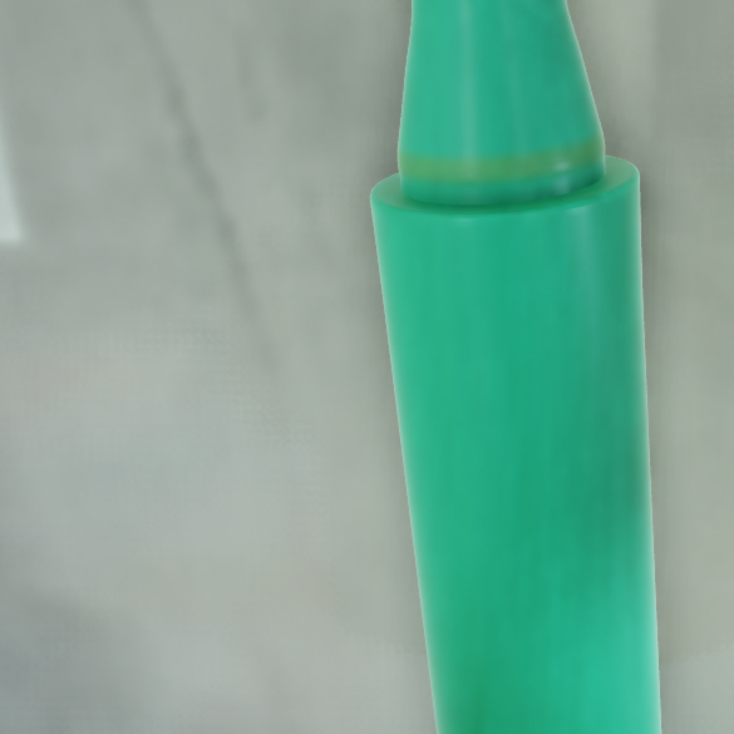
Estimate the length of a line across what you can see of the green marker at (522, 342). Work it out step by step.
Real span: about 1.4 cm
Edge pixels: (389, 348), (644, 338)
Span in the image = sqrt((644 - 389)^2 + (348 - 338)^2) = 255 px
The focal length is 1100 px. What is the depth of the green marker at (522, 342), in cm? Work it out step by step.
Depth = focal length * real span / span in the image = 1100 * 1.4 / 255 = 6.0 cm
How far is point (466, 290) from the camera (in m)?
0.056
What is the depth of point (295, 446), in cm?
9.6
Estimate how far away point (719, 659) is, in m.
0.101
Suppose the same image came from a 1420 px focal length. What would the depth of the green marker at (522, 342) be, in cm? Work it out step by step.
Depth = focal length * real span / span in the image = 1420 * 1.4 / 255 = 7.8 cm
